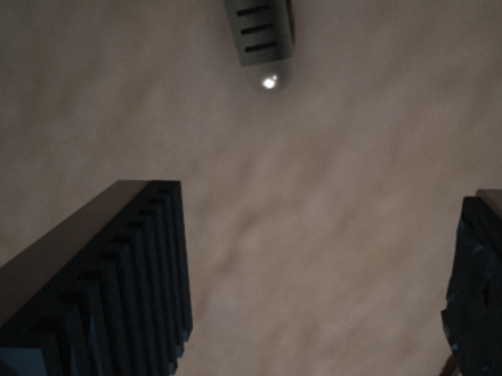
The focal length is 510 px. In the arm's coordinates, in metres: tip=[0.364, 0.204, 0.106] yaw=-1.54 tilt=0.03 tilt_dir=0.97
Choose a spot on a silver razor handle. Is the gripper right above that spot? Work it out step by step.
Silver razor handle: pixel (258, 37)
Spot straight below the gripper: (320, 165)
Offset right in the image ≈ -0.014 m
Offset up in the image ≈ 0.029 m
Image right, in the arm's axes = (cos(yaw), sin(yaw)) = (cos(-1.54), sin(-1.54)) = (0.031, -1.000)
Image up, in the arm's axes = (-sin(yaw), cos(yaw)) = (1.000, 0.031)
Move = offset right * image right + offset up * image up = -0.014 * (0.031, -1.000) + 0.029 * (1.000, 0.031) = (0.029, 0.015) m
Goal = tip + move = (0.364, 0.204) + (0.029, 0.015) = (0.393, 0.219) m
Length of the move = sqrt(0.029^2 + 0.015^2) = 0.033 m
Lined up (within 0.02 m)? 0.033 >= 0.02, so no
